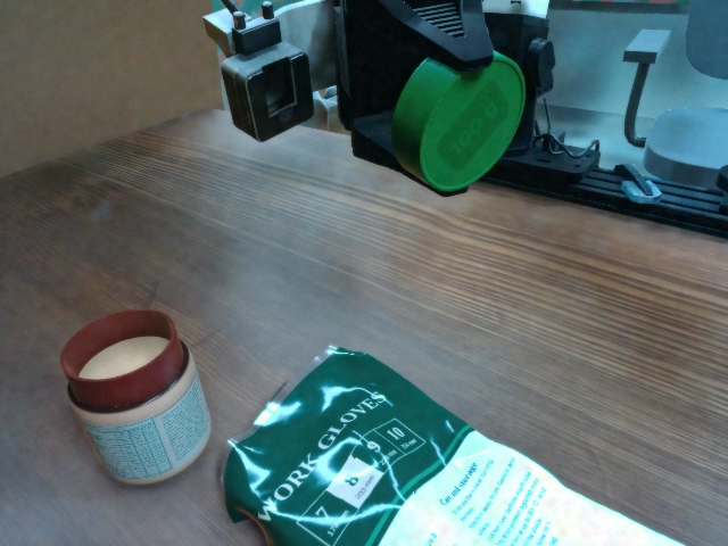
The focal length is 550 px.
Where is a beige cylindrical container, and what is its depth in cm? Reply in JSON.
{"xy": [148, 418], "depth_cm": 28.6}
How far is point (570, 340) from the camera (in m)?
0.399
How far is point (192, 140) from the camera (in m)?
0.804
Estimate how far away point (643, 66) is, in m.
1.401
